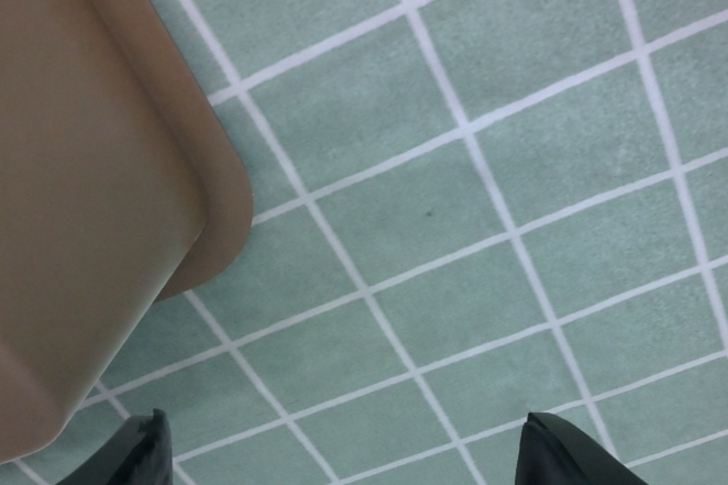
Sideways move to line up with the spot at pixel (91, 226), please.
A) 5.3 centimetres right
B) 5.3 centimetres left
B
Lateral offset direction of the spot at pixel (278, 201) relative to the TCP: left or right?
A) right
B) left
B
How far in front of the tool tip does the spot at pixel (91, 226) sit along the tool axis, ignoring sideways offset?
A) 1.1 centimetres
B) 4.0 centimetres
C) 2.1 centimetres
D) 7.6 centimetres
D
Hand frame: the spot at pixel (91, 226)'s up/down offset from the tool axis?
1.7 centimetres up
